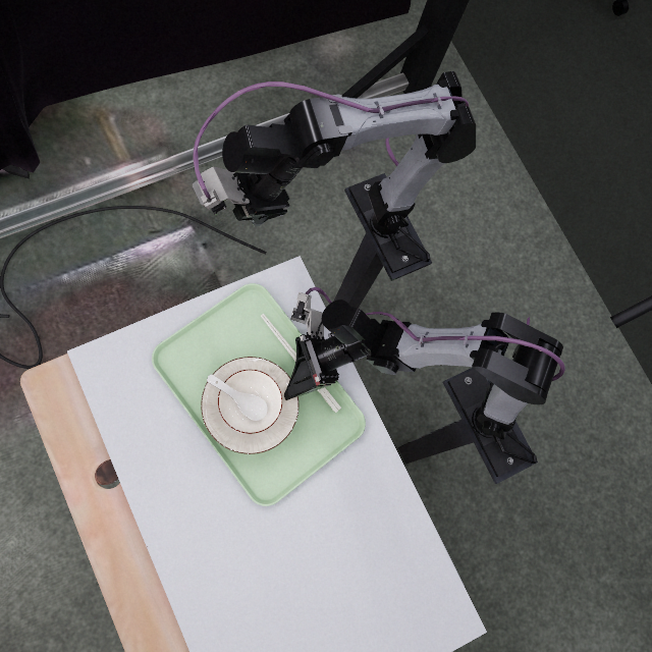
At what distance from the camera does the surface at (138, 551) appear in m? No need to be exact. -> 1.3 m.
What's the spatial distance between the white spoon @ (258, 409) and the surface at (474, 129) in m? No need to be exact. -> 0.6 m.
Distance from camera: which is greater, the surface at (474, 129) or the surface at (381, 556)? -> The surface at (381, 556).
